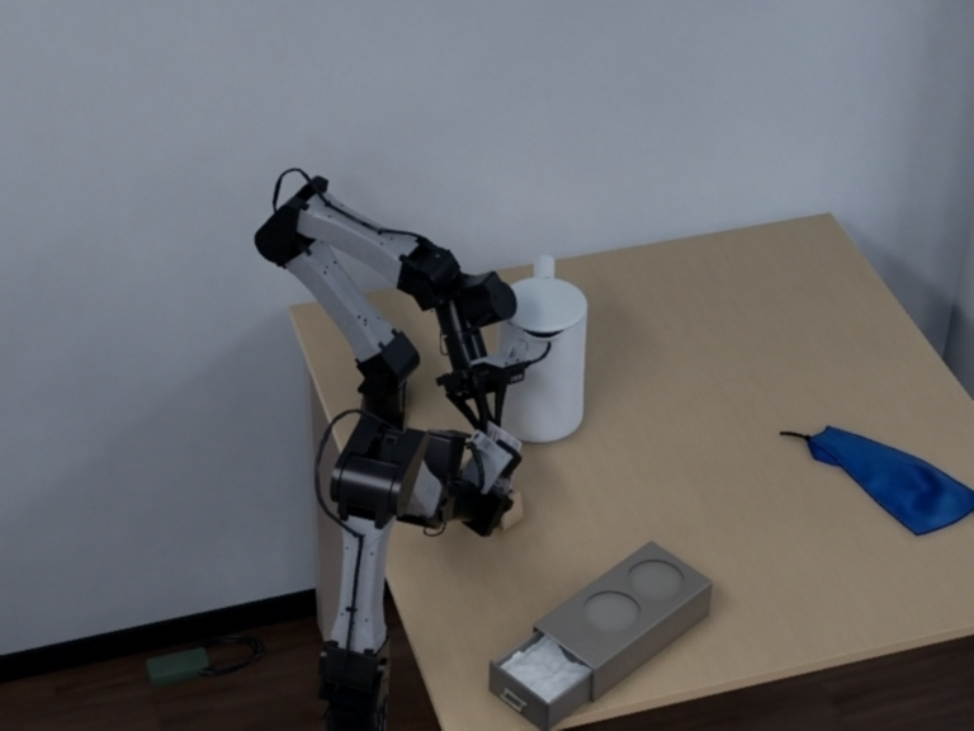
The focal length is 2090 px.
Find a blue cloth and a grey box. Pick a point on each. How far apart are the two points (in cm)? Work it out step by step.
Blue cloth: at (897, 472), depth ≈ 322.7 cm
Grey box: at (646, 579), depth ≈ 295.5 cm
Gap in the image plane ≈ 43.1 cm
Depth gap = 322.7 - 295.5 = 27.2 cm
Distance = sqrt(gap in the image plane^2 + depth gap^2) = sqrt(43.1^2 + 27.2^2) = 51.0 cm
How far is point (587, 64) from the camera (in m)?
3.47
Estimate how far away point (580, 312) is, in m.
3.17
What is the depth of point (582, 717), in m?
2.85
